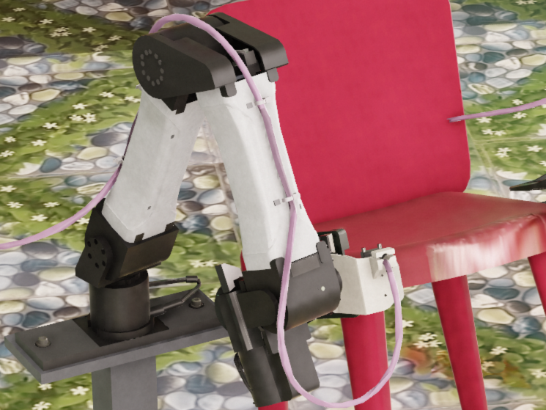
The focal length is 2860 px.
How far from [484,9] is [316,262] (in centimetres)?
215.4

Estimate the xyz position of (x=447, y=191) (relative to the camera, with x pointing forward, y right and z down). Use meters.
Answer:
(3.199, 0.195, -0.016)

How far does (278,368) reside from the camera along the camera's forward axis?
2764 millimetres

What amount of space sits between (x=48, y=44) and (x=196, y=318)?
1.775 meters

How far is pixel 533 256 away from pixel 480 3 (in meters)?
1.899

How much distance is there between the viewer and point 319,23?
3165mm

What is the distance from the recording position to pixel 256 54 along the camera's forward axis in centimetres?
273.3

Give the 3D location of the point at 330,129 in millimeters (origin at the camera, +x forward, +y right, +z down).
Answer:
(3153, 63, -83)

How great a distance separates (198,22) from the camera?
2.706m

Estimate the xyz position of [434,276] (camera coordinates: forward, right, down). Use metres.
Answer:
(2.906, 0.165, 0.072)

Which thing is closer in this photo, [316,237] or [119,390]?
[316,237]

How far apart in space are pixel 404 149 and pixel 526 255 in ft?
0.922

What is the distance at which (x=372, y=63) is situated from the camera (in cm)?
318.3

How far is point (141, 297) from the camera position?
2.958 metres

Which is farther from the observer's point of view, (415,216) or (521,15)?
(521,15)

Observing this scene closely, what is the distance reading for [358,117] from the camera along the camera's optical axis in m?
3.168

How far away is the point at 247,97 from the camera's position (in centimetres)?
268.6

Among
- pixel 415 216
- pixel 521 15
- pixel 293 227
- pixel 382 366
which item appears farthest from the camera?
pixel 521 15

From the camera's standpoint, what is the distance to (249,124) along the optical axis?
2.688 metres

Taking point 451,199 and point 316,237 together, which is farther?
point 451,199

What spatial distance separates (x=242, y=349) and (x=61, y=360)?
241mm

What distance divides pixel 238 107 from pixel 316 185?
47.0 centimetres

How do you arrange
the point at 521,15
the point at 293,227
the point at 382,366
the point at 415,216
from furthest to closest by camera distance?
the point at 521,15 → the point at 415,216 → the point at 382,366 → the point at 293,227
